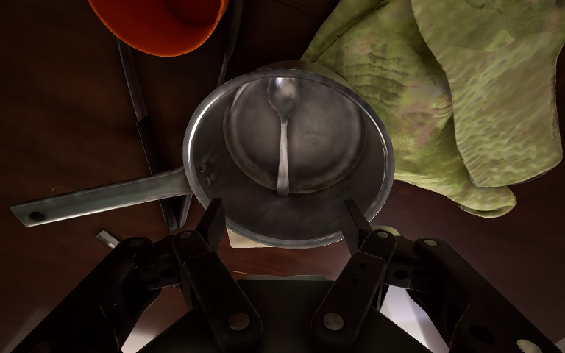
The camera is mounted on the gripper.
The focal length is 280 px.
Is the spot at pixel [325, 255] nearer the camera than the utensil at [141, 120] is? (yes/no)
no
Of the two, the spot at pixel [7, 170] and the teaspoon at [288, 93], which is closest to the camera?
the teaspoon at [288, 93]
Distance, the spot at pixel [490, 321] to the utensil at [141, 120]?
~28.0 cm
What is the distance between the camera and the spot at pixel [455, 296]?
~9.6 cm
What distance separates the spot at pixel [376, 280] from the camera?
~9.2 cm
Compute the norm of the vector from the teaspoon at [288, 93] to the spot at pixel [376, 280].
~19.1 cm
Which is at less depth: the spot at pixel [490, 321] or the spot at pixel [526, 306]?
the spot at pixel [490, 321]
If I drew a straight line from the spot at pixel [325, 255] to the spot at pixel [526, 306], how long would it be?
~33.1 cm
